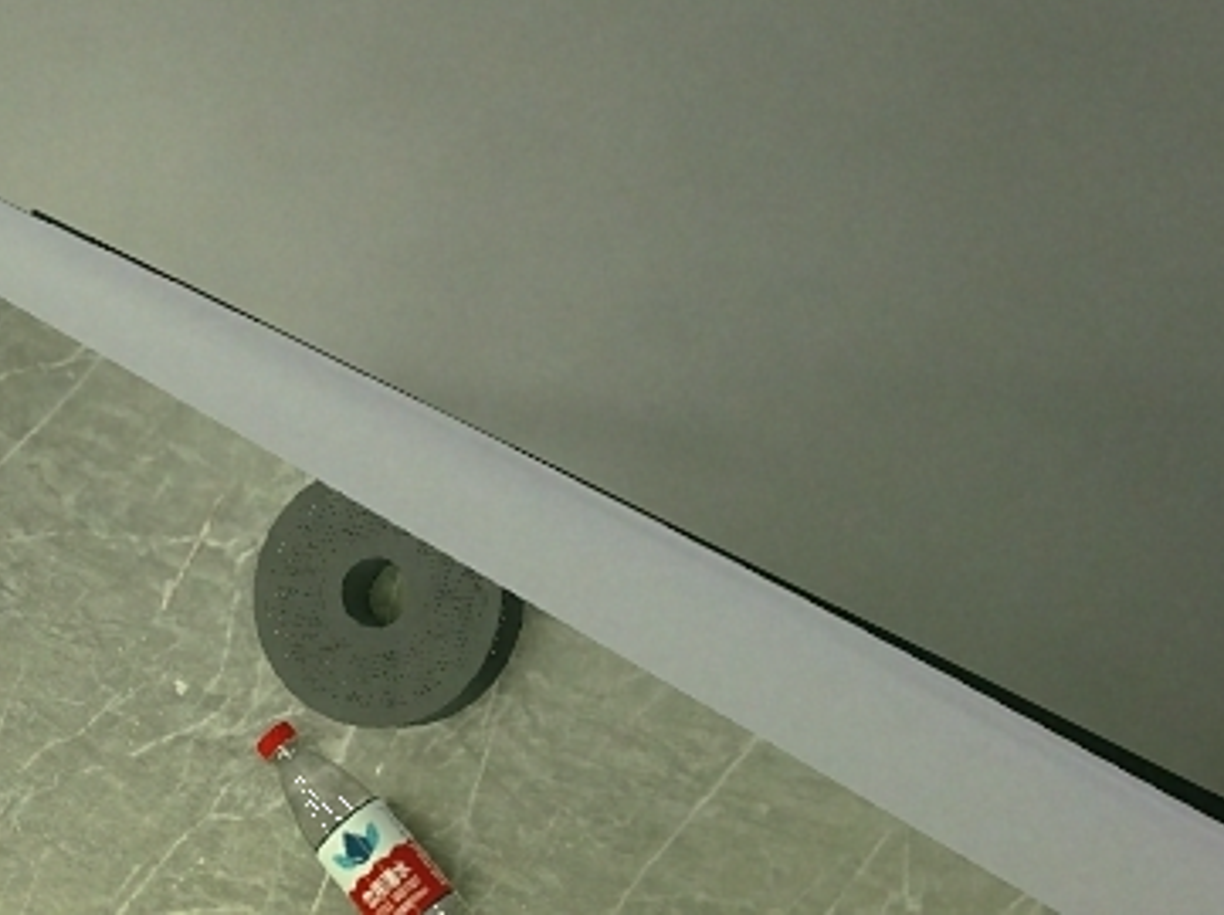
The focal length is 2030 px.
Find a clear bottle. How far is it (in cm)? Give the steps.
Position in the image: (340, 808)
Opposite edges: (326, 869), (393, 814)
Span in the image = √((393 - 326)² + (869 - 814)²) = 87 px
Real span ≈ 6.4 cm
Depth = focal length · real span / span in the image = 2030 · 6.4 / 87 = 149.3 cm
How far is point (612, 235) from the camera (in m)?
2.39
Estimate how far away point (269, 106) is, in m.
2.57
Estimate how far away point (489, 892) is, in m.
1.52
